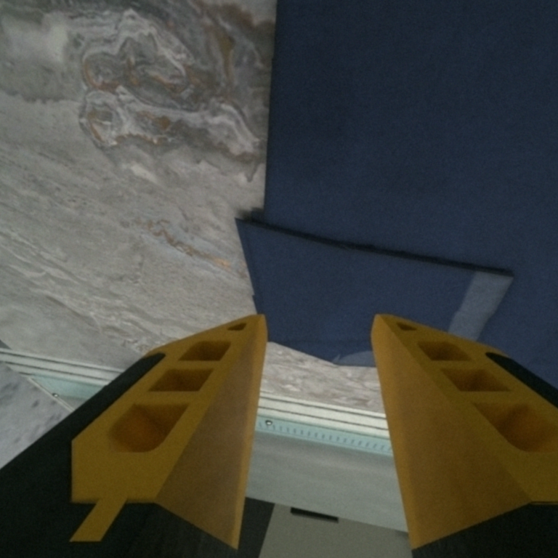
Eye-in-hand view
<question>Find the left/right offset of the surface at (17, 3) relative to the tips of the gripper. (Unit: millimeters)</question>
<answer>136 millimeters to the left</answer>
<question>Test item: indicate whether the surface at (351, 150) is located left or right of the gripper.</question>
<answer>right</answer>
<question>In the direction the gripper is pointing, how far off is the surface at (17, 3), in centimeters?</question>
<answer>roughly 9.4 centimeters</answer>
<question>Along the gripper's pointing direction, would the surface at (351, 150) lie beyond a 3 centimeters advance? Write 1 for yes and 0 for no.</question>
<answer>1</answer>
